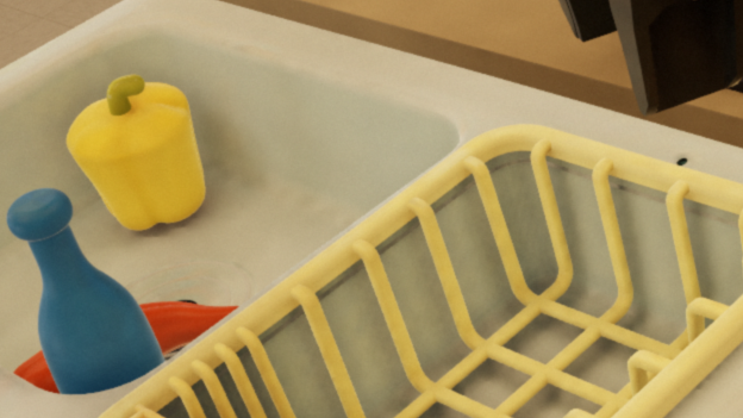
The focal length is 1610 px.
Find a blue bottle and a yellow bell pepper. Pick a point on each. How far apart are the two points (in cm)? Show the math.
Blue bottle: at (101, 336), depth ≈ 46.1 cm
Yellow bell pepper: at (148, 162), depth ≈ 61.1 cm
Difference in the image plane ≈ 6.4 cm
Depth difference = 61.1 − 46.1 = 15.0 cm
Distance = √(difference in the image plane² + depth difference²) = √(6.4² + 15.0²) = 16.3 cm
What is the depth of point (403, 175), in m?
0.58
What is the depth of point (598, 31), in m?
0.39
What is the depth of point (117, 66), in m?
0.66
